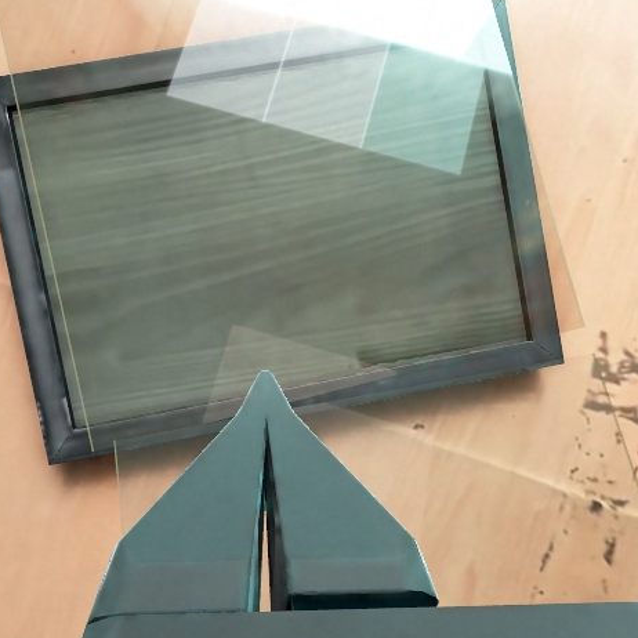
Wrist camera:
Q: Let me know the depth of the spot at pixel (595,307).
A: 269 mm
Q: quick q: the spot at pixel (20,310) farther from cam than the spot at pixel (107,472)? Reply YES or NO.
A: NO
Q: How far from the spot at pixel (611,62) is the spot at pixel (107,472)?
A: 479 mm
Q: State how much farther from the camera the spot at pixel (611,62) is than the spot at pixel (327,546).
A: 225 mm
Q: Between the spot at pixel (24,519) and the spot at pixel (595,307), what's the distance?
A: 449 mm
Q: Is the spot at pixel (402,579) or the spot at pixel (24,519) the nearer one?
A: the spot at pixel (402,579)
